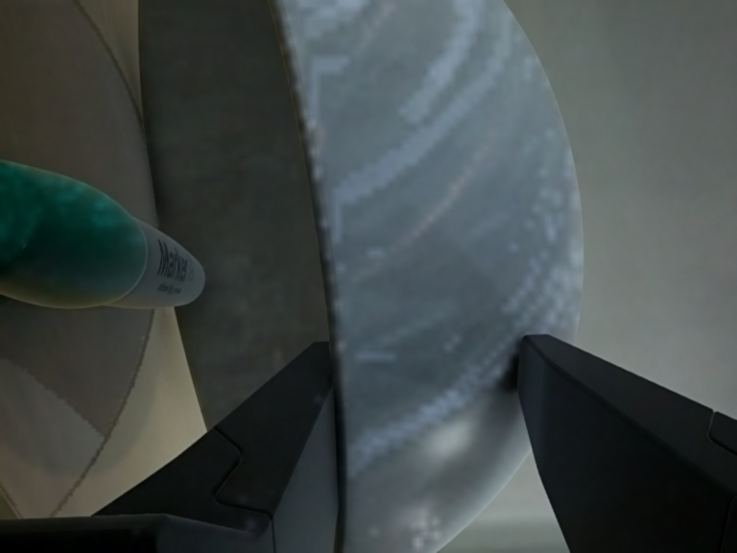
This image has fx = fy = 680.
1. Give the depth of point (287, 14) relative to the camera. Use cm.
approximately 8.5 cm
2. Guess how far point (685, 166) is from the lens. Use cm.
approximately 77.0 cm
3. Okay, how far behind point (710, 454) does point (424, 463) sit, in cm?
approximately 3.6 cm
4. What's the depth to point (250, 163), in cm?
approximately 23.5 cm
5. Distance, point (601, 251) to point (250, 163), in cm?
approximately 69.5 cm
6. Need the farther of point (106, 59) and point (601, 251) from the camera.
point (601, 251)
